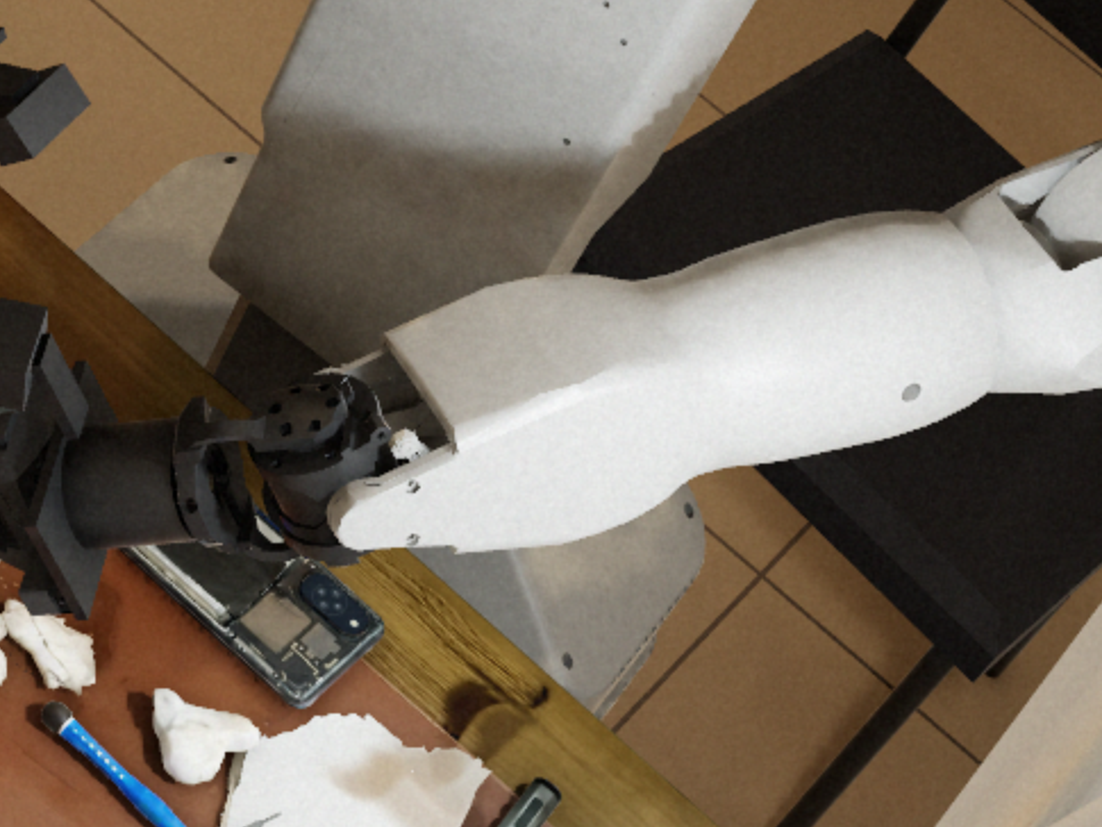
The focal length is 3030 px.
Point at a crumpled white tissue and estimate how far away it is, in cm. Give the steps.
Pixel: (187, 759)
Edges: (183, 783), (209, 709)
Span in the image = √((209 − 183)² + (783 − 709)²) = 78 px
Actual span ≈ 3.8 cm
Depth = focal length × actual span / span in the image = 3030 × 3.8 / 78 = 147.6 cm
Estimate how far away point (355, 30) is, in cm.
160.2
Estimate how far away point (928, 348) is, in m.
1.391
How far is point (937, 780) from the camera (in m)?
2.552
